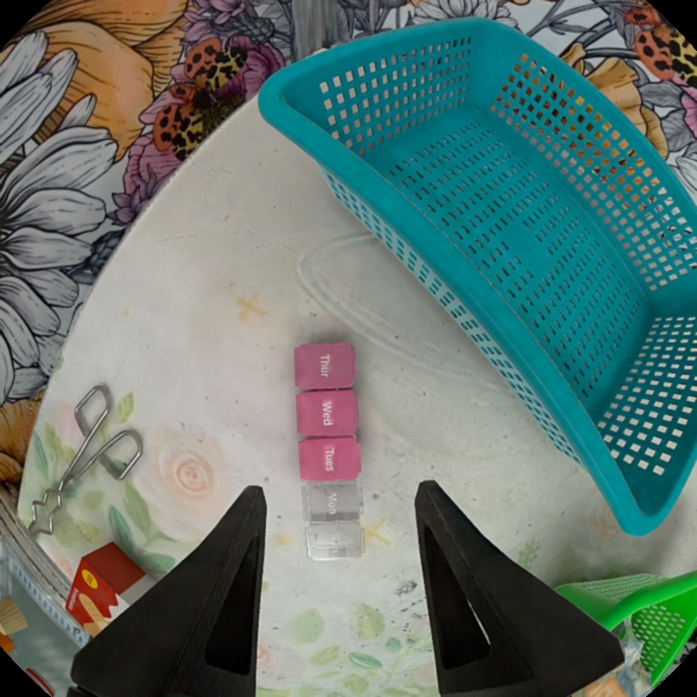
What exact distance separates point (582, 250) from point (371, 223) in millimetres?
202

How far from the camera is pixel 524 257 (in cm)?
22.3

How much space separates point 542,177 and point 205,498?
40.7 centimetres

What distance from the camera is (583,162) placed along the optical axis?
0.199 metres

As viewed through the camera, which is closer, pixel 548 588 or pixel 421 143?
pixel 548 588

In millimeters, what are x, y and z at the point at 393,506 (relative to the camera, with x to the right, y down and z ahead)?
(32, 111, 201)

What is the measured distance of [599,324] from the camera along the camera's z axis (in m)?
0.217

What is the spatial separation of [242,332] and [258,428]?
0.069m

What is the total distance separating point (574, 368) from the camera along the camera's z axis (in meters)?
0.211

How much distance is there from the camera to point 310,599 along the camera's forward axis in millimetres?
189

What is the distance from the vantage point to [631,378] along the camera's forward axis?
0.215 metres

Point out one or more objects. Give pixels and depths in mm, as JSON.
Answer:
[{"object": "teal basket", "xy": [361, 185], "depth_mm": 118}]

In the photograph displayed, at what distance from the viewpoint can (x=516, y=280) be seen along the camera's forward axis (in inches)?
8.65

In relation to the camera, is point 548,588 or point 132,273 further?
point 132,273

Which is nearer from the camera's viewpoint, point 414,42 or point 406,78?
point 414,42

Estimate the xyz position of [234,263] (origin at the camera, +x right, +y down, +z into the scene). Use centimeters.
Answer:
(-8.6, -6.4, 22.3)

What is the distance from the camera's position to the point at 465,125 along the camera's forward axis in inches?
9.51

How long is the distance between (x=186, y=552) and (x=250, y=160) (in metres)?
0.335
